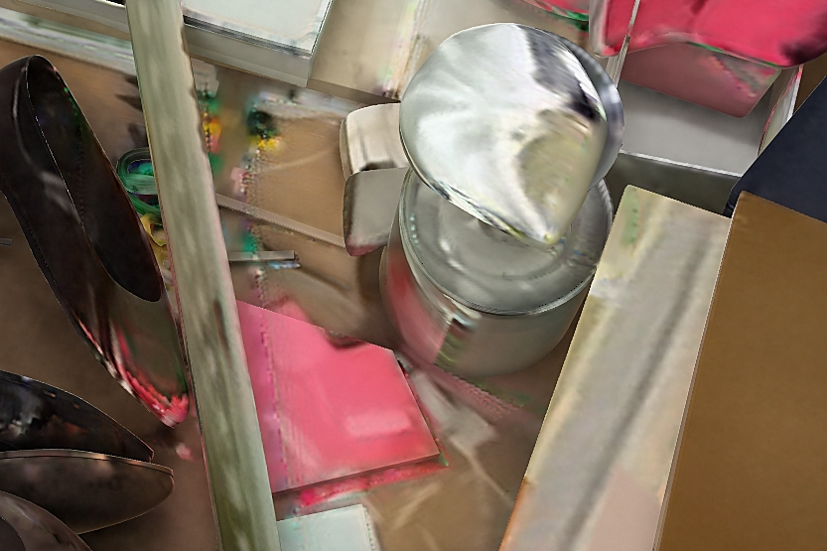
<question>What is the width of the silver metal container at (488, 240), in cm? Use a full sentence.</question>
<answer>The physical width of the silver metal container at (488, 240) comes out to 13 centimeters.</answer>
